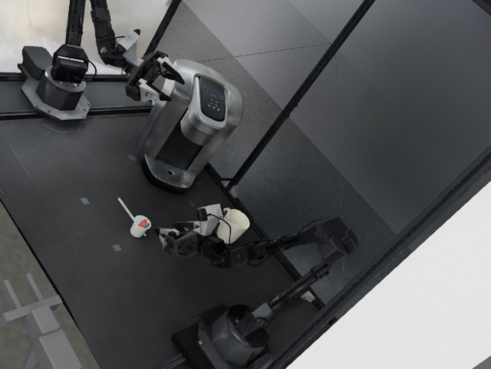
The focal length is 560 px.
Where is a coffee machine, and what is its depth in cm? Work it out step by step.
Position in the image: (182, 135)
Edges: (171, 165), (216, 71)
Apparent size = √((216 − 171)² + (165 − 71)²) = 104 px
Physical size ≈ 33.9 cm
Distance from the camera = focal length × physical size / apparent size = 560 × 33.9 / 104 = 182.5 cm
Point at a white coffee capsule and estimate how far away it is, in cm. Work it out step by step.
Position in the image: (143, 222)
Edges: (131, 233), (146, 218)
Apparent size = √((146 − 131)² + (233 − 218)²) = 21 px
Physical size ≈ 5.9 cm
Distance from the camera = focal length × physical size / apparent size = 560 × 5.9 / 21 = 157.3 cm
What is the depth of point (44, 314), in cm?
90.6
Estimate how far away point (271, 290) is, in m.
1.721
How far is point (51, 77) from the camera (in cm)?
168.2
